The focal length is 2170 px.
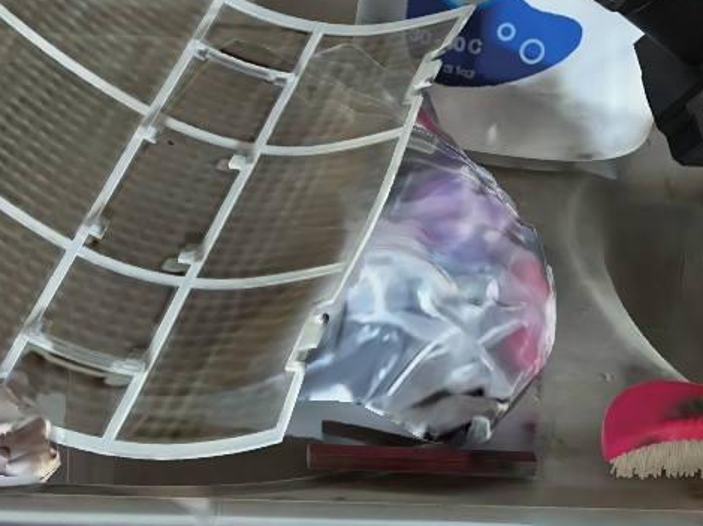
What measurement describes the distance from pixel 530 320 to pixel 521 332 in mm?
12

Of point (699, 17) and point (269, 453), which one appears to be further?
point (699, 17)

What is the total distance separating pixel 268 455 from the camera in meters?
1.006

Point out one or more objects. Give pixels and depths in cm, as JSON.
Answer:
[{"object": "dark red stick", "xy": [326, 456], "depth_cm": 95.5}]

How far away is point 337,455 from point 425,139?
0.686ft

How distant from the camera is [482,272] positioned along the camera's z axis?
1.010 meters

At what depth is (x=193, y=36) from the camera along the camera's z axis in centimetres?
111.2

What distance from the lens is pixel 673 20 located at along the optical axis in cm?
109.3

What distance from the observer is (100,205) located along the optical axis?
1.025m

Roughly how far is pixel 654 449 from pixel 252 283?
19.6 cm

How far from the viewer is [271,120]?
3.533 feet

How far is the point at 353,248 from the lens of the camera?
96.0 centimetres

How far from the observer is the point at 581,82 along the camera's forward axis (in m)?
1.227

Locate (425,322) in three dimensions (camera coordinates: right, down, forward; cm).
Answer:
(3.4, 2.7, 98.6)

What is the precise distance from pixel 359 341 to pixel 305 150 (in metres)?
0.115

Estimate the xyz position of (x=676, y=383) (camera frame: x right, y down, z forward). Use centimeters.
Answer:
(15.0, 5.6, 100.7)

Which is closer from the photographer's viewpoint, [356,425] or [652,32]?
[356,425]

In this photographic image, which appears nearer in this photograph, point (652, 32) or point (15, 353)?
point (15, 353)
